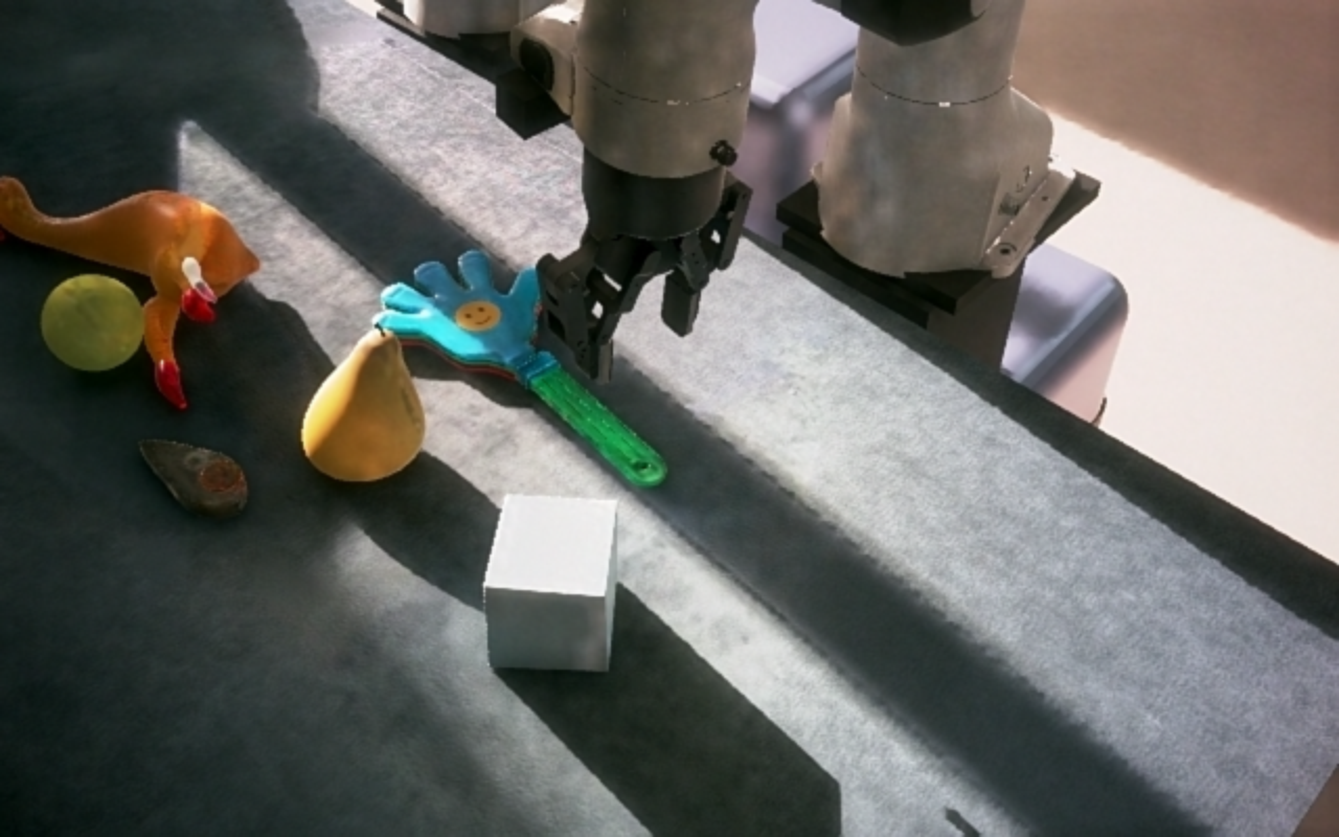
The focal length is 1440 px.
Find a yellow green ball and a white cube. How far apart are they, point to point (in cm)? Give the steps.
Yellow green ball: at (76, 310), depth ≈ 95.5 cm
White cube: at (568, 599), depth ≈ 78.3 cm
Difference in the image plane ≈ 37.9 cm
Depth difference = 95.5 − 78.3 = 17.2 cm
Straight-line distance = √(difference in the image plane² + depth difference²) = √(37.9² + 17.2²) = 41.6 cm
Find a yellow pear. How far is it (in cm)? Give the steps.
Location: (367, 419)
Edge pixels: (326, 473), (408, 372)
Span in pixels = √((408 − 326)² + (473 − 372)²) = 130 px
Actual span ≈ 8.3 cm
Depth = focal length × actual span ÷ span in pixels = 1440 × 8.3 ÷ 130 = 91.9 cm
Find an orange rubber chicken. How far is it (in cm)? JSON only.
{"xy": [206, 241], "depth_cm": 101.0}
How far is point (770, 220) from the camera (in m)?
1.31
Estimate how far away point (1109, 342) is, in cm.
162.0
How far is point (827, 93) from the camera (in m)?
1.25
